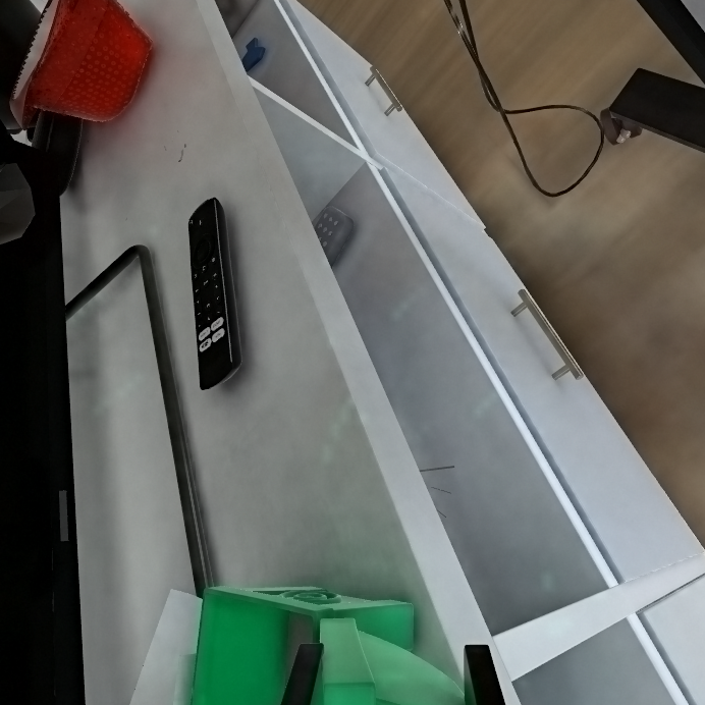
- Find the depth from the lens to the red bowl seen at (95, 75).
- I'd say 60.6 centimetres.
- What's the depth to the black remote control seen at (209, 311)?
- It's about 40.3 centimetres away.
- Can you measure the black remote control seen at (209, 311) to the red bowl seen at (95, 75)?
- The distance is about 38.4 centimetres.
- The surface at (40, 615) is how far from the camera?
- The camera is 38.9 centimetres from the surface at (40, 615).
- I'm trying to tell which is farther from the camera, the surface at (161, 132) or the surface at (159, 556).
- The surface at (161, 132) is further.
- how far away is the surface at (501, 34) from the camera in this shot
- 105.8 centimetres or so.
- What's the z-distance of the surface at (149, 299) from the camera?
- Roughly 49.3 centimetres from the viewpoint.
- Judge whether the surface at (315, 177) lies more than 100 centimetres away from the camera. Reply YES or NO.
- NO
